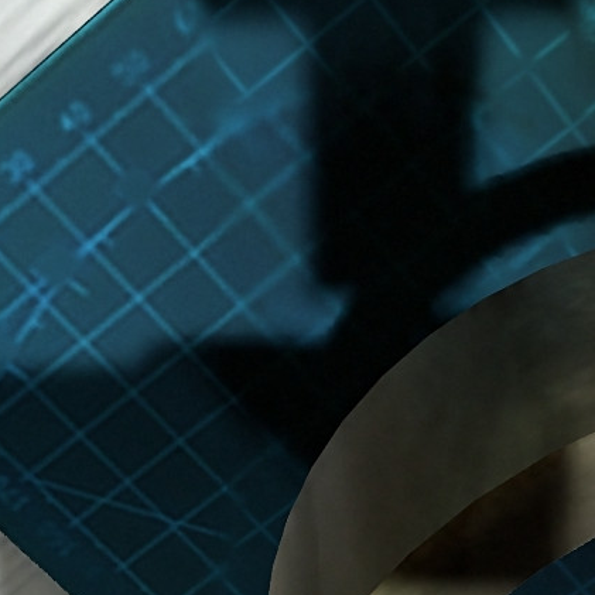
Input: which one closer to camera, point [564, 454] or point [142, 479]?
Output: Point [564, 454]
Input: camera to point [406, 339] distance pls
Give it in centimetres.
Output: Around 15.2 centimetres
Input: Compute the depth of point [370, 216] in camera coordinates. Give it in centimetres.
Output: Around 14.5 centimetres
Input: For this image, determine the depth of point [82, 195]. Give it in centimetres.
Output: Around 14.1 centimetres
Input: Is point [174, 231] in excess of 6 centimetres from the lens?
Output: Yes
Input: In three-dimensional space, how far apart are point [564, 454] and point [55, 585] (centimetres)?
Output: Around 11.3 centimetres
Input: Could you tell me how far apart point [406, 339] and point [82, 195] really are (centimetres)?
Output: Around 5.0 centimetres
